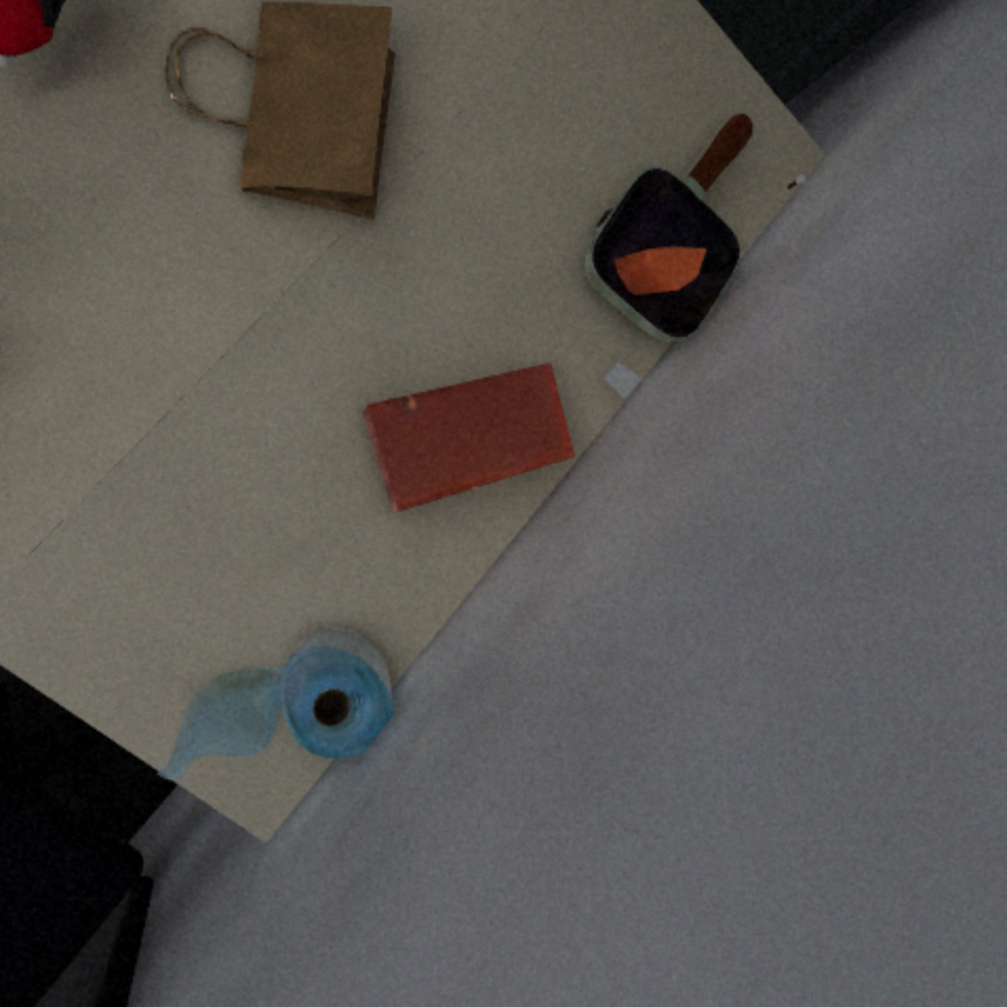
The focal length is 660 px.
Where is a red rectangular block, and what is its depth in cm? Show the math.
Pixel: (424, 437)
Edge pixels: (377, 460), (561, 407)
Apparent span = √((561 − 377)² + (460 − 407)²) = 191 px
Actual span ≈ 23.4 cm
Depth = focal length × actual span / apparent span = 660 × 23.4 / 191 = 80.9 cm
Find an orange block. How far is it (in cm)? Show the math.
Pixel: (645, 266)
Edge pixels: (619, 275), (701, 263)
Apparent span = √((701 − 619)² + (275 − 263)²) = 83 px
Actual span ≈ 10.0 cm
Depth = focal length × actual span / apparent span = 660 × 10.0 / 83 = 79.5 cm
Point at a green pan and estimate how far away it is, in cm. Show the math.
Pixel: (664, 218)
Edge pixels: (632, 181), (741, 253)
Apparent span = √((741 − 632)² + (253 − 181)²) = 131 px
Actual span ≈ 17.6 cm
Depth = focal length × actual span / apparent span = 660 × 17.6 / 131 = 88.7 cm
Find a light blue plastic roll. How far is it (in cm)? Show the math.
Pixel: (342, 666)
Edge pixels: (183, 712), (389, 686)
Apparent span = √((389 − 183)² + (712 − 686)²) = 208 px
Actual span ≈ 22.4 cm
Depth = focal length × actual span / apparent span = 660 × 22.4 / 208 = 71.1 cm
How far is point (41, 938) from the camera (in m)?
0.938
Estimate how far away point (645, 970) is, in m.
0.289
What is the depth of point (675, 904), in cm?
30.0
